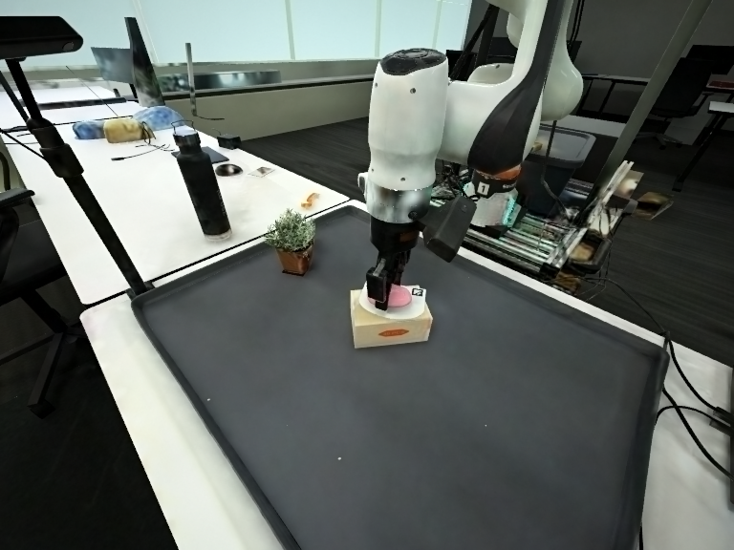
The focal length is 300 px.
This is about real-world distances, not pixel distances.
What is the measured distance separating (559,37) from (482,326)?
23.24 inches

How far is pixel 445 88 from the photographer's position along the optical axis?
31.2cm

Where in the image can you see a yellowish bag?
(126,134)

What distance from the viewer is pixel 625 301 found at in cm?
178.8

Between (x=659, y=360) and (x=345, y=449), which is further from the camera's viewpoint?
(x=659, y=360)

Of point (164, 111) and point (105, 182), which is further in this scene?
point (164, 111)

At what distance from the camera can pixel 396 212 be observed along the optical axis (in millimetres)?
380

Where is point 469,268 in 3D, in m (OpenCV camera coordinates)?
(0.249, -0.015, 0.722)

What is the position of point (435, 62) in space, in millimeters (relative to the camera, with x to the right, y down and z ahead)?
(67, -210, 294)

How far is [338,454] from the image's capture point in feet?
1.31

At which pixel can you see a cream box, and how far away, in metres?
(373, 331), 0.513 metres

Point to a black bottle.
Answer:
(197, 189)

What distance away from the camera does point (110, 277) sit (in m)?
0.68

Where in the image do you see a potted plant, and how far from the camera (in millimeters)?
[299,261], 656 millimeters

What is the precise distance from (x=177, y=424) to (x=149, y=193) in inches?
36.24

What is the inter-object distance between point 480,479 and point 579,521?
0.372 ft

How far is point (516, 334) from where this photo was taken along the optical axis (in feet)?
1.87

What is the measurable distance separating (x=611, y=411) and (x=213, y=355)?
0.65 meters

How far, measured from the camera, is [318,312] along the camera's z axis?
60.0 centimetres

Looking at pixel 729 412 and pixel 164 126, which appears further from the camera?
pixel 164 126

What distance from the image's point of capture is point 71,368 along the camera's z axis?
1.33 m
